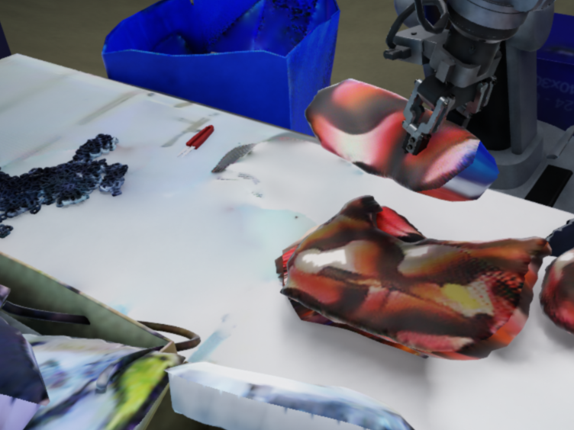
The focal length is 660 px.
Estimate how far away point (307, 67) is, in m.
1.445
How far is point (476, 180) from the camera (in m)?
0.691
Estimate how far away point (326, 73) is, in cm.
157.8
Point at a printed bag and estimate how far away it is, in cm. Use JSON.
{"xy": [346, 114], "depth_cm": 76.9}
